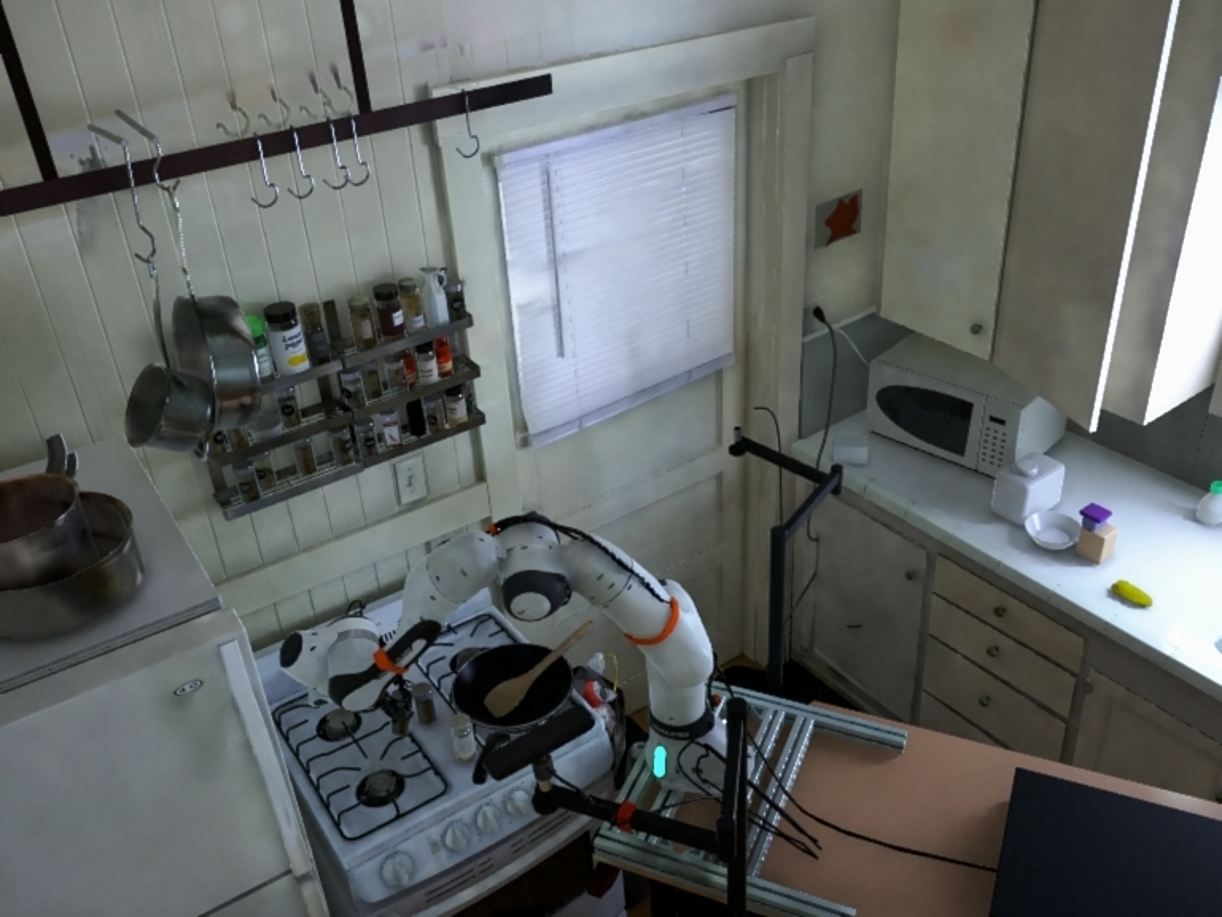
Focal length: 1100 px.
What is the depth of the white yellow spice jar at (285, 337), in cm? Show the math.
Physical size ≈ 14.6 cm
Edges: (277, 302), (295, 373)
Size in the image = √((295 − 277)² + (373 − 302)²) = 73 px
Depth = focal length × physical size ÷ size in the image = 1100 × 14.6 ÷ 73 = 220.0 cm
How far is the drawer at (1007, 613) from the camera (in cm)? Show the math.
Physical size ≈ 44.7 cm
Edges: (935, 571), (1081, 656)
Size in the image = √((1081 − 935)² + (656 − 571)²) = 169 px
Depth = focal length × physical size ÷ size in the image = 1100 × 44.7 ÷ 169 = 290.9 cm
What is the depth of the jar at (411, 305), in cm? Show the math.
Physical size ≈ 12.3 cm
Edges: (406, 277), (416, 334)
Size in the image = √((416 − 406)² + (334 − 277)²) = 58 px
Depth = focal length × physical size ÷ size in the image = 1100 × 12.3 ÷ 58 = 233.3 cm
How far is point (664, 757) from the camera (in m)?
2.286
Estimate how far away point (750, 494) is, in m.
3.492
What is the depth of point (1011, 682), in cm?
296.2
